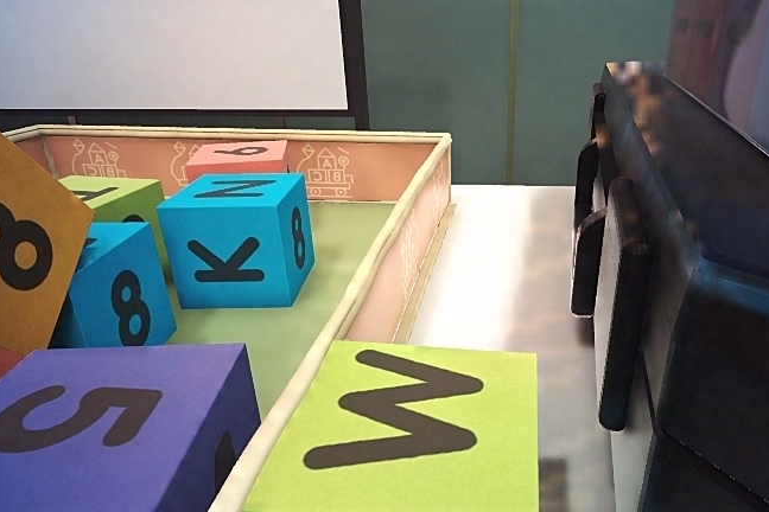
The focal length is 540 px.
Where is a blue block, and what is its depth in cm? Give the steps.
Position in the image: (223, 219)
Edge pixels: (163, 242), (312, 239)
Apparent size = √((312 − 163)² + (242 − 239)²) = 149 px
Real size ≈ 6.7 cm
Distance from the camera = focal length × real size / apparent size = 540 × 6.7 / 149 = 24.3 cm
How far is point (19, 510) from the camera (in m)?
0.086
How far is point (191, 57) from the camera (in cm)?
120.1
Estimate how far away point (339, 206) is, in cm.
36.5
